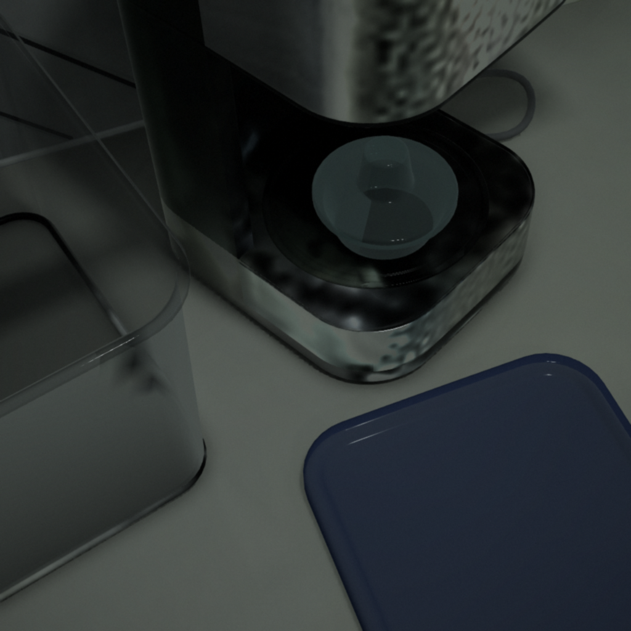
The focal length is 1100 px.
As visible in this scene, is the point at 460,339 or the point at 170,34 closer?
the point at 170,34

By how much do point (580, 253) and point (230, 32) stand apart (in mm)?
259

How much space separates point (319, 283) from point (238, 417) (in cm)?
7.6

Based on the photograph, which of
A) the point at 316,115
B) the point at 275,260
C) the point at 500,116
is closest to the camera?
the point at 316,115

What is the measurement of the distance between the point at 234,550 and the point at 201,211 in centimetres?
15.9

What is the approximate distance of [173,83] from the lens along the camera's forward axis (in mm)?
462

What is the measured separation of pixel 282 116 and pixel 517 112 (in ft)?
0.515

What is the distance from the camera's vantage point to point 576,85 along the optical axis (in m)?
0.660

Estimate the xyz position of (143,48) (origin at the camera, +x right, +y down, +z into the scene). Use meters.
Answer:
(-0.072, -0.112, 0.461)

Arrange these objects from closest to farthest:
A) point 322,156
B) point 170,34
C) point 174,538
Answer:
1. point 170,34
2. point 174,538
3. point 322,156

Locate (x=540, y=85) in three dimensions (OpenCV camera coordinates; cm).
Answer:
(13.5, -13.8, 66.1)

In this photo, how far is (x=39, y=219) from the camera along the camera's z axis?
0.606 metres

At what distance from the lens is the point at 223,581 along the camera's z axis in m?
0.482

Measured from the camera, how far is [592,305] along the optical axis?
1.848ft

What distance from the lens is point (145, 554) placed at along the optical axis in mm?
491

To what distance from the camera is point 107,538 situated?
0.496 m

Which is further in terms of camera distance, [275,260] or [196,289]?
[196,289]

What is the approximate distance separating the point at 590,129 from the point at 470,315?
16.0 centimetres

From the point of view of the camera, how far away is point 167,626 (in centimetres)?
47.1

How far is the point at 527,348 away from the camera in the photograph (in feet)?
1.802

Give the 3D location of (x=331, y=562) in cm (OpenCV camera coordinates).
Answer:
(0.7, 10.9, 48.6)

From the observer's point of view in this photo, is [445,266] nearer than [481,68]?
No

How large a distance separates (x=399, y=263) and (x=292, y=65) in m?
0.156
